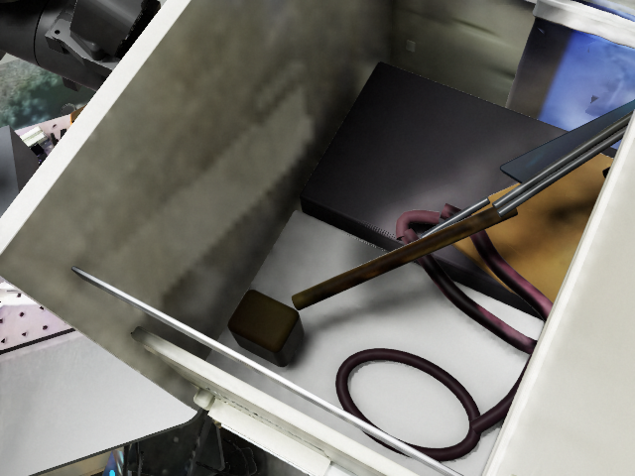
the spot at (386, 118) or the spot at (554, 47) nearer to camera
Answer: spot at (554, 47)
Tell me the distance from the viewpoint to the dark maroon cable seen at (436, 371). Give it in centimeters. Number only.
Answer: 41.7
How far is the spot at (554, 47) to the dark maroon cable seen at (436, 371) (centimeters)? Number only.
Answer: 22.0
